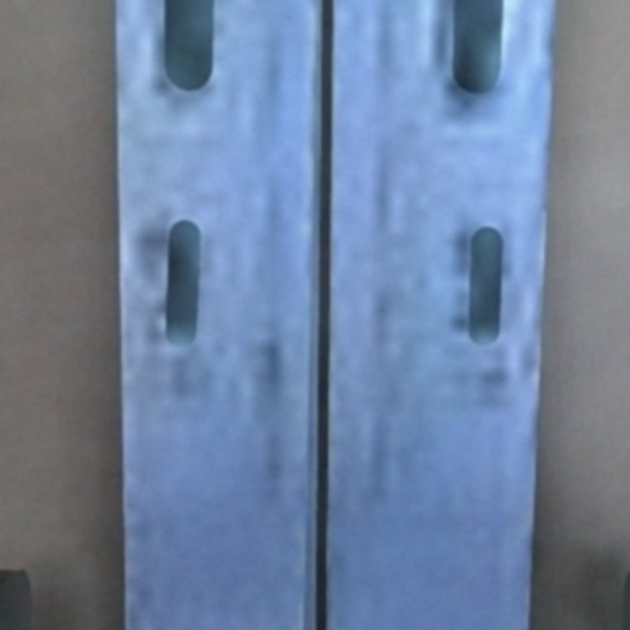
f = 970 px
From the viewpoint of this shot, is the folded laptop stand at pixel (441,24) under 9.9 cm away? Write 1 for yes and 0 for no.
0
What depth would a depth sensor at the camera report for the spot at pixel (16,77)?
15.7 cm
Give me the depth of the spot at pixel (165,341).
13.8 cm
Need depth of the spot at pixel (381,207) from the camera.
13.7 cm
